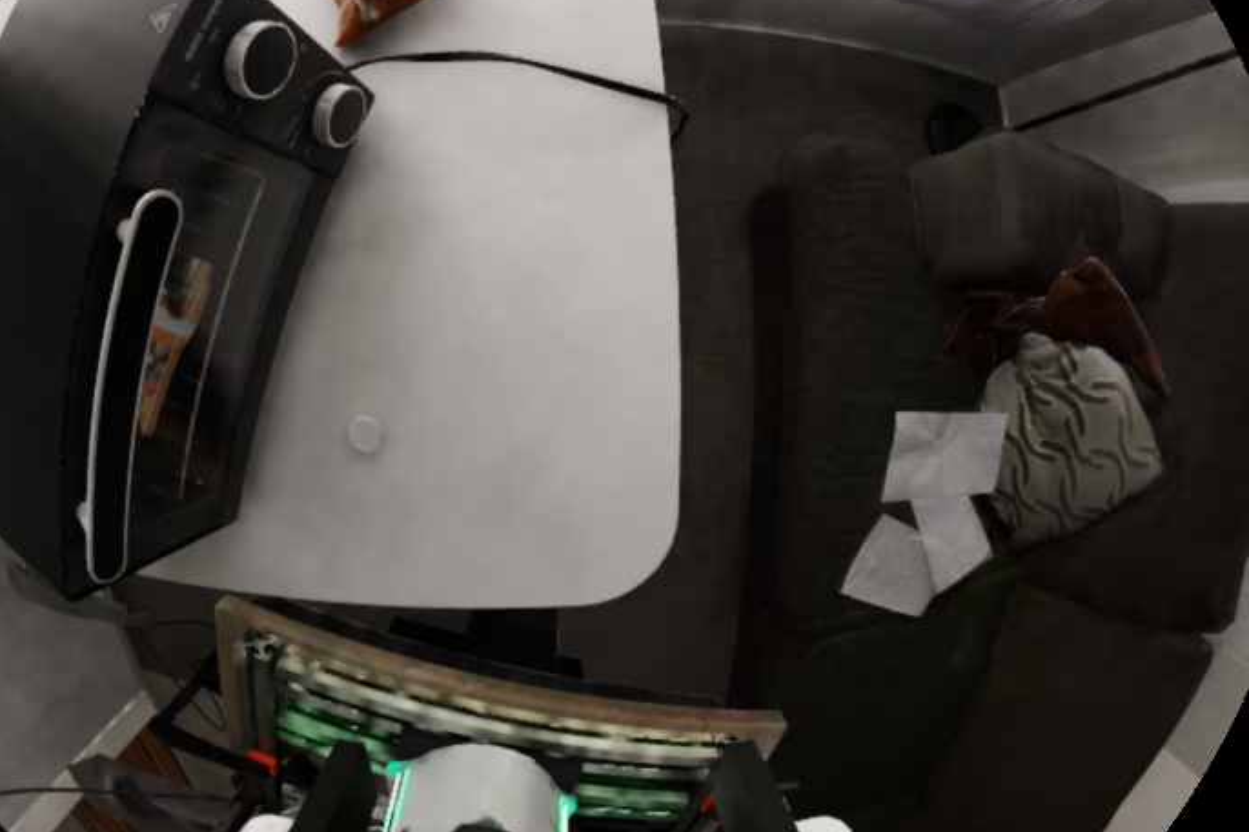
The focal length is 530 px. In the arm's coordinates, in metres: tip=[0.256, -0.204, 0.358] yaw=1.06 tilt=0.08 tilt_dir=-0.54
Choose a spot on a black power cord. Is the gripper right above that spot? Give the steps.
Black power cord: at (481, 59)
Going straight down, the gripper lands at: (549, 456)
Gap right in the picture ≈ -0.045 m
Gap up in the picture ≈ 0.281 m
Picture right, in the arm's axes = (cos(yaw), sin(yaw)) = (cos(1.06), sin(1.06)) = (0.489, 0.872)
Picture up, in the arm's axes = (-sin(yaw), cos(yaw)) = (-0.872, 0.489)
Move = gap right · picture right + gap up · picture up = -0.045 · (0.489, 0.872) + 0.281 · (-0.872, 0.489) = (-0.267, 0.098) m
New position = tip + move = (0.256, -0.204) + (-0.267, 0.098) = (-0.011, -0.106) m
Length of the move = √((-0.267)² + 0.098²) = 0.284 m
Lined up (within 0.02 m)? 0.284 ≥ 0.02, so no
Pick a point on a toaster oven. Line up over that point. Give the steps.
Toaster oven: at (71, 343)
Going straight down, the gripper lands at: (549, 456)
Gap right in the picture ≈ -0.224 m
Gap up in the picture ≈ 0.103 m
Picture right, in the arm's axes = (cos(yaw), sin(yaw)) = (cos(1.06), sin(1.06)) = (0.489, 0.872)
Picture up, in the arm's axes = (-sin(yaw), cos(yaw)) = (-0.872, 0.489)
Move = gap right · picture right + gap up · picture up = -0.224 · (0.489, 0.872) + 0.103 · (-0.872, 0.489) = (-0.199, -0.145) m
New position = tip + move = (0.256, -0.204) + (-0.199, -0.145) = (0.057, -0.349) m
Length of the move = √((-0.199)² + (-0.145)²) = 0.246 m
Lined up before moving (within 0.02 m)? 0.246 ≥ 0.02, so no
